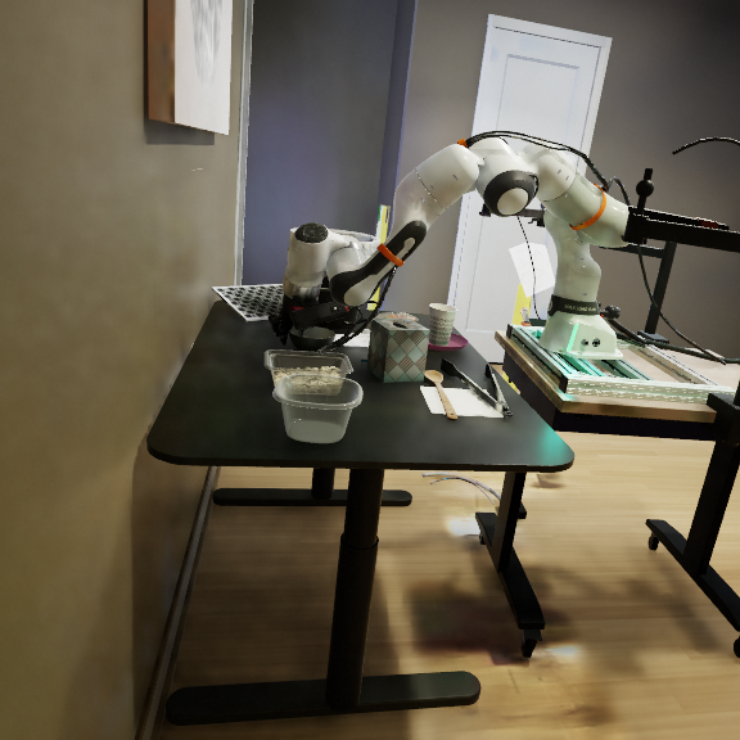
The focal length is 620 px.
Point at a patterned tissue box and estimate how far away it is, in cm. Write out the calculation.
Location: (409, 344)
Edges: (395, 381), (401, 318)
Apparent size = √((401 - 395)² + (381 - 318)²) = 63 px
Actual size ≈ 16.5 cm
Depth = focal length · actual size / apparent size = 620 · 16.5 / 63 = 162.4 cm
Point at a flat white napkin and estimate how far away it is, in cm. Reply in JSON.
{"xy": [463, 398], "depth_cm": 145.2}
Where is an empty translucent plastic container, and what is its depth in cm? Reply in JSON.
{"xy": [326, 411], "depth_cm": 109.3}
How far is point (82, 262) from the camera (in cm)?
71.5
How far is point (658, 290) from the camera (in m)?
2.00
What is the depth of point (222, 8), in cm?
150.6
